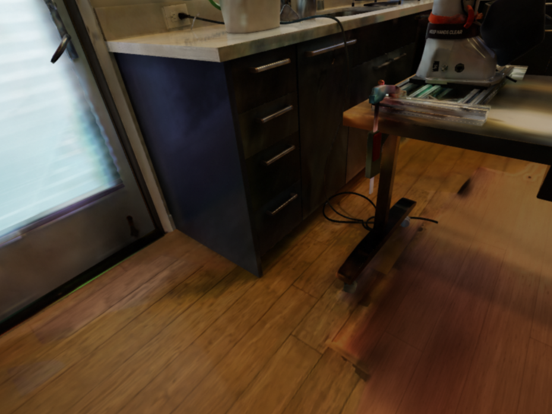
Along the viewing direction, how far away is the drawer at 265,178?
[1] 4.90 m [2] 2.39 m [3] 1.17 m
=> 3
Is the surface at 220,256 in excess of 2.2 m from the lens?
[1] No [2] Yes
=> 1
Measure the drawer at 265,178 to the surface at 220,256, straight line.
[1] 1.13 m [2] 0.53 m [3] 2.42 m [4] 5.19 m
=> 2
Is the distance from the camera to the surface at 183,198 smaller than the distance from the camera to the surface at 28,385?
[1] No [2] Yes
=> 1
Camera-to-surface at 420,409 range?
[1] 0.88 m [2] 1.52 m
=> 1
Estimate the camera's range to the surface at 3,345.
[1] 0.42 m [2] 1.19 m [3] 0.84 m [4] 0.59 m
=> 2
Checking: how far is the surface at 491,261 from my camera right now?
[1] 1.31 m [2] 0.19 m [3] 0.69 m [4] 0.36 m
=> 1
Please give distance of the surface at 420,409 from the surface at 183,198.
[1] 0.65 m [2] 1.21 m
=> 2
